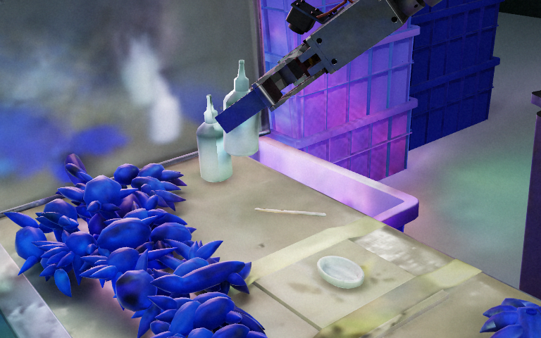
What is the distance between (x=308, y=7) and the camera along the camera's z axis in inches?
26.30

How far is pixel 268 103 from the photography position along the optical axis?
65.7 cm

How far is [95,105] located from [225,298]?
1.146 ft

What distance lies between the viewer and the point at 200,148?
31.02 inches

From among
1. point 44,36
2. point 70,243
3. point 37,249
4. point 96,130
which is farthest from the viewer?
point 96,130

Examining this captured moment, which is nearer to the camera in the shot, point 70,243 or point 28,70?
point 70,243

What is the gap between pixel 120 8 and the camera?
0.759 m

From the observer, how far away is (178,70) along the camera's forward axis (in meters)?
0.818

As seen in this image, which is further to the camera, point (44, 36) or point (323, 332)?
point (44, 36)

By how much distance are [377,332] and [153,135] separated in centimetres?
40.3

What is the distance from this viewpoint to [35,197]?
768 millimetres

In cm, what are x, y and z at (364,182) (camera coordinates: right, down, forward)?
(16.7, 2.3, 124.6)

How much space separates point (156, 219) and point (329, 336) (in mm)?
198

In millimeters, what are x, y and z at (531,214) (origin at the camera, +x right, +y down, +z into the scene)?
(398, 69, 1070)

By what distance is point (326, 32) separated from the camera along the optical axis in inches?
24.68

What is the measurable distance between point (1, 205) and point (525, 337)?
1.773ft

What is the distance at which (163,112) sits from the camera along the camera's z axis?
82.2 cm
